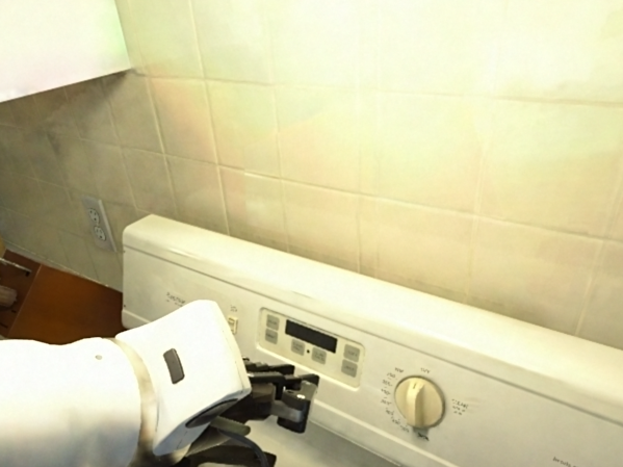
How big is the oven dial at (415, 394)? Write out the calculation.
True size ≈ 5.1 cm
Edge pixels: (407, 378), (431, 425)
Apparent size = √((431 - 407)² + (425 - 378)²) = 53 px
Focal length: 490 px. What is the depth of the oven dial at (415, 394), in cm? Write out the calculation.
Depth = focal length · true size / apparent size = 490 · 5.1 / 53 = 47.2 cm
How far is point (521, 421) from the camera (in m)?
0.440
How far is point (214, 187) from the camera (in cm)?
70.4
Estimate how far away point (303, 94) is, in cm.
53.9
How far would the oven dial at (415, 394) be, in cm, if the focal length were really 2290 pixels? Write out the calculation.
Depth = focal length · true size / apparent size = 2290 · 5.1 / 53 = 220.4 cm
